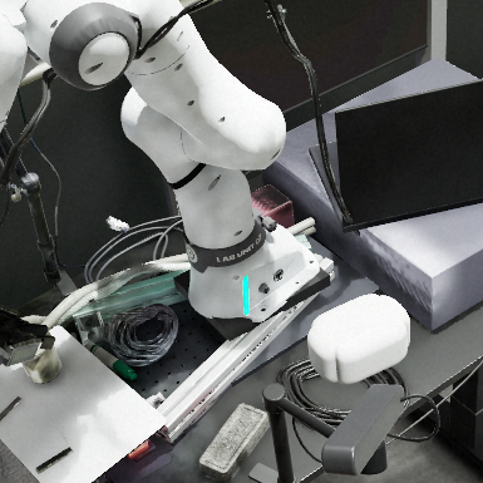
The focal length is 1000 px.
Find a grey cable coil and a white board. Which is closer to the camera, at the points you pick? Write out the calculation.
Grey cable coil: pixel (141, 314), depth ~ 171.5 cm
White board: pixel (77, 424), depth ~ 152.5 cm
Compare the depths: 152.5 < 171.5
Closer to the camera: white board
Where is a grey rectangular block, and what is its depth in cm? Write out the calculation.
Pixel: (240, 428)
Edge pixels: (209, 477), (258, 409)
Size in pixels = sqrt((258 - 209)**2 + (477 - 409)**2) = 84 px
Actual size ~ 13.0 cm
Depth = focal length * actual size / size in pixels = 1000 * 13.0 / 84 = 154.8 cm
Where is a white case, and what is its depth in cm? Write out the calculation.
Pixel: (358, 343)
Edge pixels: (310, 361), (408, 316)
Size in pixels = sqrt((408 - 310)**2 + (361 - 316)**2) = 108 px
Actual size ~ 16.4 cm
Depth = focal length * actual size / size in pixels = 1000 * 16.4 / 108 = 151.9 cm
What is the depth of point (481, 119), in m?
1.54
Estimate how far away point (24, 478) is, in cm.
261.0
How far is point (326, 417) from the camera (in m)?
1.51
